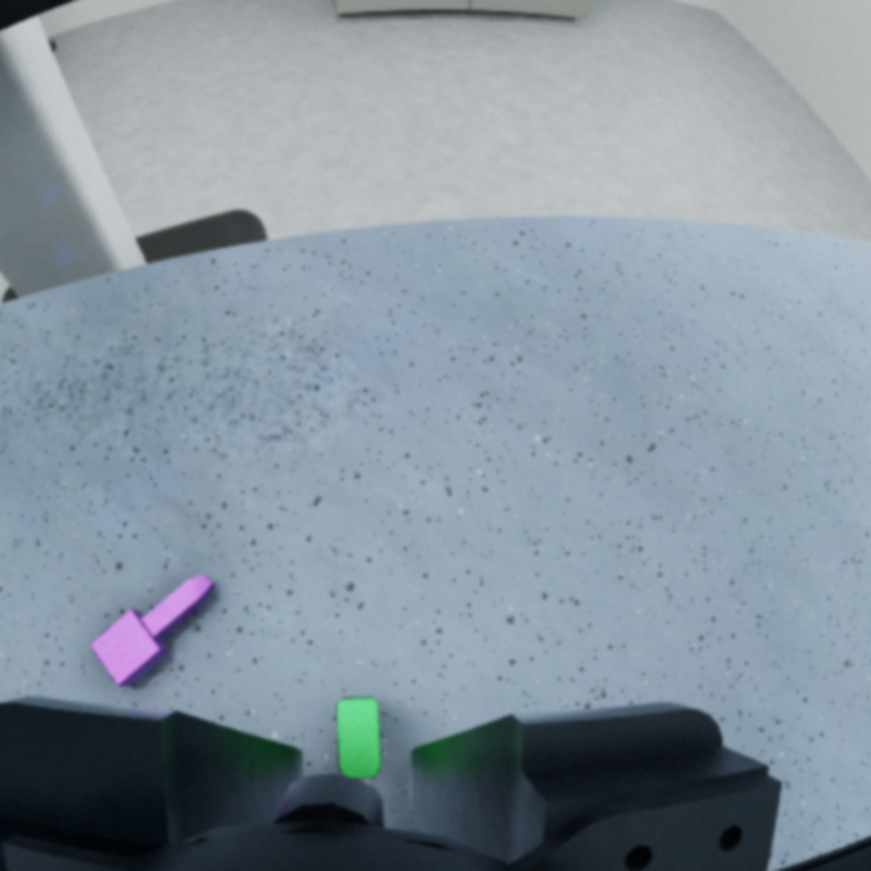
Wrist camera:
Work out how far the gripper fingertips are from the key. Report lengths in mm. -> 86 mm
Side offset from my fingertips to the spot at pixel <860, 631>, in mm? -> 207 mm right
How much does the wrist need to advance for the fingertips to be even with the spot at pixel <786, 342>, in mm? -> 68 mm
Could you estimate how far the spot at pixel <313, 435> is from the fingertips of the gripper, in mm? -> 114 mm
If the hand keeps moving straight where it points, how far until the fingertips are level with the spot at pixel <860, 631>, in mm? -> 43 mm
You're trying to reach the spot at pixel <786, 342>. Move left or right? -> Right
